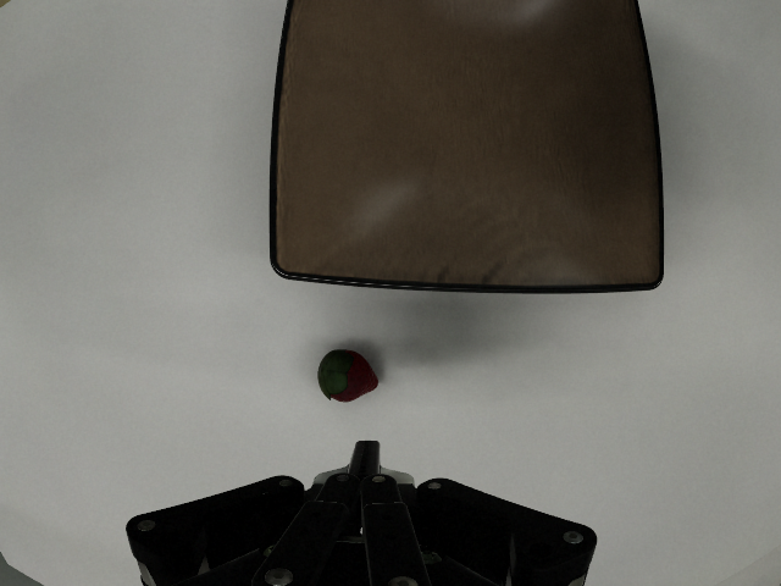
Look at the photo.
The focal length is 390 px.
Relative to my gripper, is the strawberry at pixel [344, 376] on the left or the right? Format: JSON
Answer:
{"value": "left"}
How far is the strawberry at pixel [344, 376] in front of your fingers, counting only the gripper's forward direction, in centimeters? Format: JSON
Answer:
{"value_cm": 5.2}
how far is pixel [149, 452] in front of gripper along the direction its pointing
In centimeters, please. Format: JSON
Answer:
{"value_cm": 9.4}
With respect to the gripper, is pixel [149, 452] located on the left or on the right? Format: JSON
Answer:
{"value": "left"}
